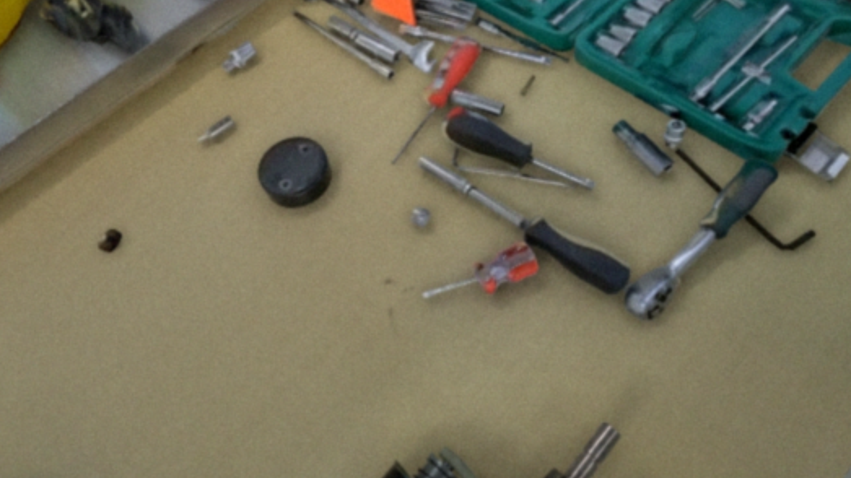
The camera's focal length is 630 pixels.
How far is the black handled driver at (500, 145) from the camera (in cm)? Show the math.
Actual size ≈ 13.0 cm
Endpoints: (444, 117), (589, 190)
Apparent size = √((589 - 444)² + (190 - 117)²) = 162 px
Depth = focal length × actual size / apparent size = 630 × 13.0 / 162 = 50.6 cm
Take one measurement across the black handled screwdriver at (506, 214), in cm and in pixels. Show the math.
Actual size ≈ 18.8 cm
Endpoints: (416, 163), (626, 282)
Apparent size = √((626 - 416)² + (282 - 163)²) = 241 px
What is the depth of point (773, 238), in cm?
45.4
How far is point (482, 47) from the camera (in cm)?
59.6
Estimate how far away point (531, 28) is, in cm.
59.2
